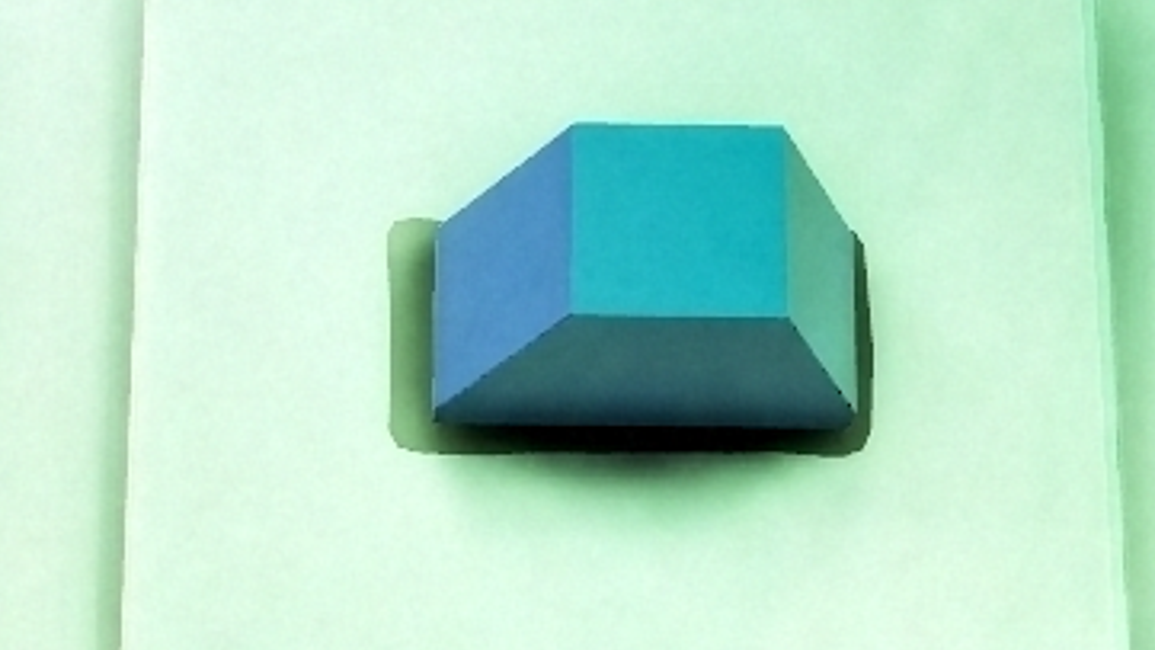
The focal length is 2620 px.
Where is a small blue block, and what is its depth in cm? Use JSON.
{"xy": [689, 273], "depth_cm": 11.7}
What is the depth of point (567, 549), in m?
0.131
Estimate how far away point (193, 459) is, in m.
0.131
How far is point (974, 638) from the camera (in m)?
0.130
